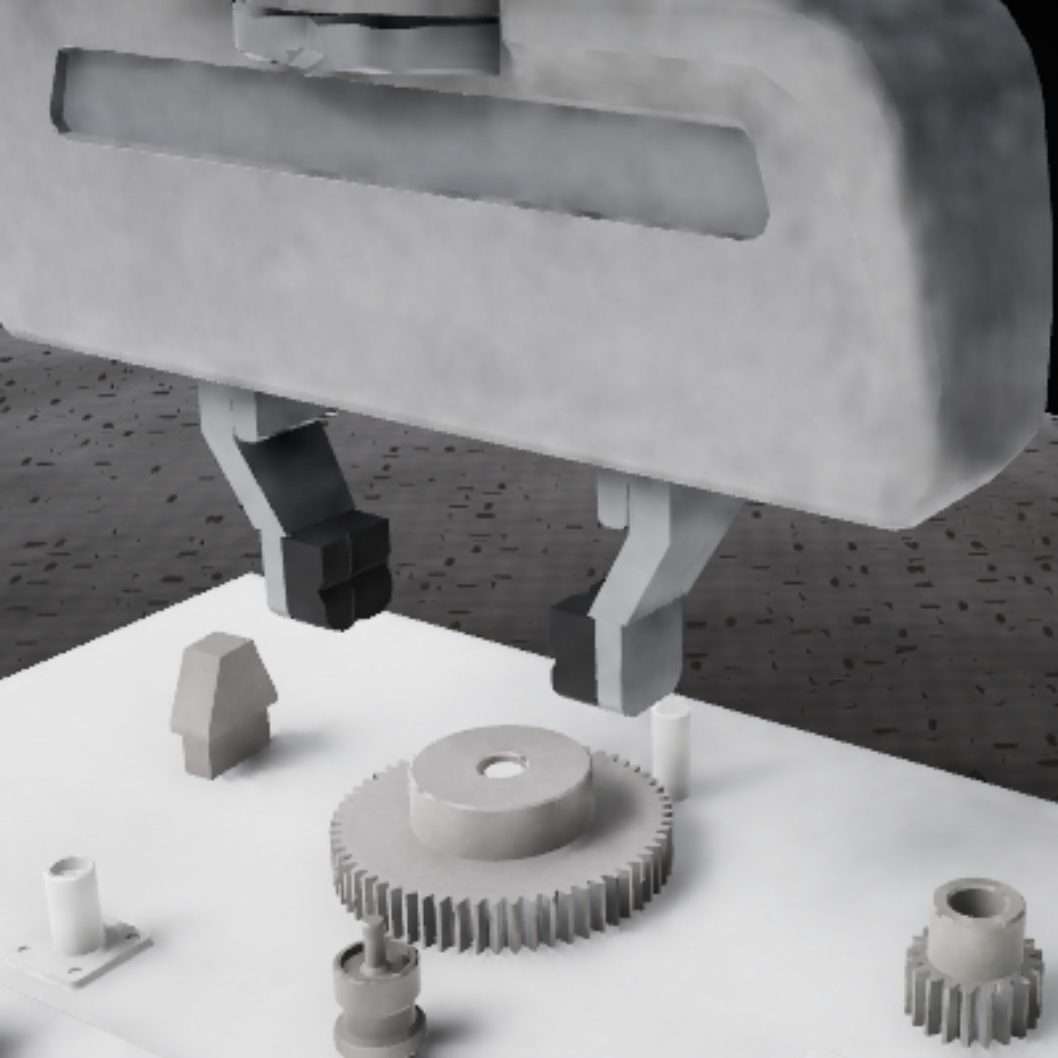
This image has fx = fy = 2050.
**Could you tell me the width of the large grey gear at (477,858)? Roughly is fine. Say it as you would aloud.**
six centimetres

**Measured side to side, is the small grey gear at (950,993) larger than 1 centimetre?**
yes

**Which one is closer up, the small grey stepped cylinder at (392,969) or the grey small upright block at (239,718)?**
the small grey stepped cylinder

**What distance is the large grey gear at (477,858) from the camera at? Roughly is fine. Say it as you would aloud.**
thirty-six centimetres

